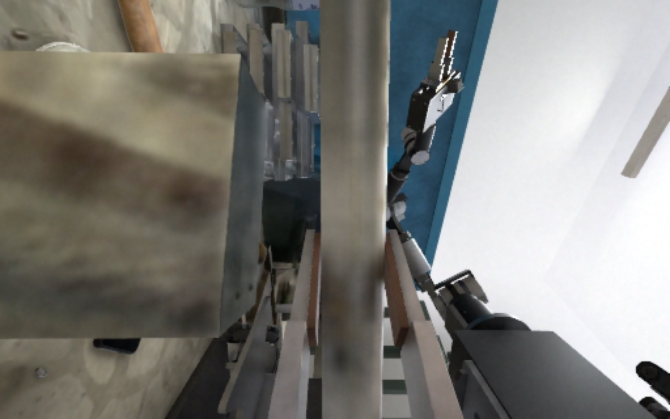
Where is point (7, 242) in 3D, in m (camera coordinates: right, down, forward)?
(-0.170, 0.017, 0.142)

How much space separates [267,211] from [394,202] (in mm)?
478

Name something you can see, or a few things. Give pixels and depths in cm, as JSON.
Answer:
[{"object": "silver metal channel plate", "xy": [361, 282], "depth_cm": 12.4}]

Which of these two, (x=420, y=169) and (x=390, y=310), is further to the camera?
(x=420, y=169)

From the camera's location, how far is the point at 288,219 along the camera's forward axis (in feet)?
3.431

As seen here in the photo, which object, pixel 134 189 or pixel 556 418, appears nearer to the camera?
pixel 134 189

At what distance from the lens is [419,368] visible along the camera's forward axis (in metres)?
0.082

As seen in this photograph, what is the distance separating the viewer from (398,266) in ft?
0.368

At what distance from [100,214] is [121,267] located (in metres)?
0.031

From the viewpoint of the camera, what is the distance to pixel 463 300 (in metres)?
0.861

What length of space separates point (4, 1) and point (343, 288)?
352 mm

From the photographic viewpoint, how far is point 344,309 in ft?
0.415

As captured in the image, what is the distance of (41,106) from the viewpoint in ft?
0.491

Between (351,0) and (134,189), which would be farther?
(134,189)

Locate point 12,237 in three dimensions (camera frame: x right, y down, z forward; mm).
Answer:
(-168, 15, 142)

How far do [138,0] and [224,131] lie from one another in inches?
12.46

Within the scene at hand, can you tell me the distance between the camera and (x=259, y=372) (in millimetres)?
535

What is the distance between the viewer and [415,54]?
934 millimetres
